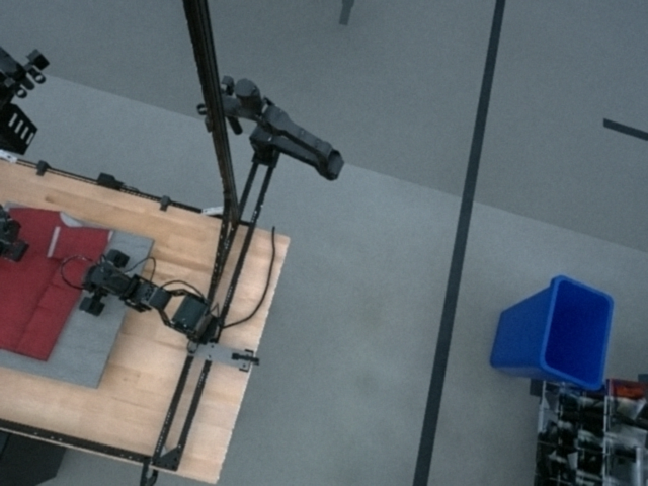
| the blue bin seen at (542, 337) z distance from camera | 1.82 m |
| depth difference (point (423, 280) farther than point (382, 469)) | 0.33 m |
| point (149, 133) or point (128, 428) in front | Point (128, 428) |
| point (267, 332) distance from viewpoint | 2.17 m |
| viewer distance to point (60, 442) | 1.19 m |
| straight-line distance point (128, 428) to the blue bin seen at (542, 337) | 1.59 m |
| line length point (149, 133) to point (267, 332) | 1.30 m |
